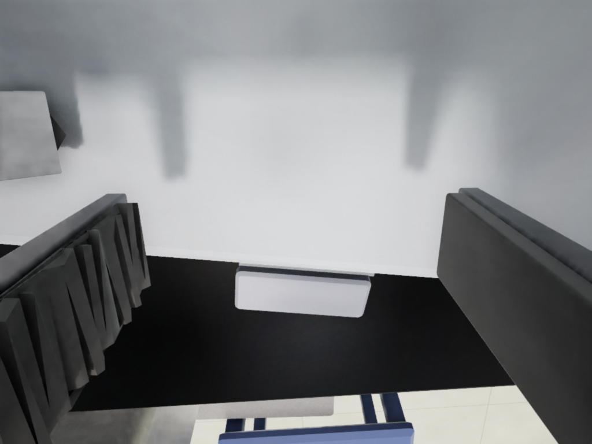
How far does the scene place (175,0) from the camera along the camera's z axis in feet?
0.357

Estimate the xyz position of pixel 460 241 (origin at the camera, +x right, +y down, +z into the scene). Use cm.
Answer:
(3.1, 0.4, 7.5)

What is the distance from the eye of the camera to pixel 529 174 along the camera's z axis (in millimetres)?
122

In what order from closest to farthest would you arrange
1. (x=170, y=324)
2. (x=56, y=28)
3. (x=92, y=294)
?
(x=92, y=294) < (x=56, y=28) < (x=170, y=324)

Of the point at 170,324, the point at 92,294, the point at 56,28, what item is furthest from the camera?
the point at 170,324

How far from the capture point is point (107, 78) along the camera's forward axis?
11.2 centimetres

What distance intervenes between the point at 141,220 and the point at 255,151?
0.039m

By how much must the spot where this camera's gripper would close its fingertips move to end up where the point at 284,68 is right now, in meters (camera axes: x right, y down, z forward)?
(-0.003, -0.047, 0.028)

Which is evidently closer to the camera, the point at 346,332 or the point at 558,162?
the point at 558,162

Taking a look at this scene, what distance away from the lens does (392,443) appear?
670 mm

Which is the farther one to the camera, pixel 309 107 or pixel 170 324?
pixel 170 324

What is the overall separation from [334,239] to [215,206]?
0.122 feet

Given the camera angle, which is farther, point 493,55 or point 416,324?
point 416,324

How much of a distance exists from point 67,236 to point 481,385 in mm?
257

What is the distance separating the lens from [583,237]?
12.6 cm

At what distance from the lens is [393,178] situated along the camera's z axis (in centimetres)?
12.0

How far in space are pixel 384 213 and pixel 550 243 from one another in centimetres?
6.7

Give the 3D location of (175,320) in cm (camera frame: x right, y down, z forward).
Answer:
(-6.6, 5.4, 22.1)

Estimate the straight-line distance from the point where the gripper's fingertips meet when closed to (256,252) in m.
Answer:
0.040

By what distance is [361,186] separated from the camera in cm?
12.0

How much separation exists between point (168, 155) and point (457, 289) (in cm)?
8.4

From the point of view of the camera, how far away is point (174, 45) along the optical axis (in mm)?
111

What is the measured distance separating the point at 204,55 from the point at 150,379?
200 millimetres

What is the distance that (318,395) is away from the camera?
248 mm

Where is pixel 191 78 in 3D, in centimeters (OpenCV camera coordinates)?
(-2.9, -4.0, 11.3)

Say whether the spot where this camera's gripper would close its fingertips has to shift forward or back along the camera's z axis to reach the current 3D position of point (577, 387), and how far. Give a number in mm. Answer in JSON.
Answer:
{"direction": "back", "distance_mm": 40}

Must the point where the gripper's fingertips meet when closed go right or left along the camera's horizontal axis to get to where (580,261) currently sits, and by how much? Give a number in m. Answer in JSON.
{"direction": "right", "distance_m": 0.036}
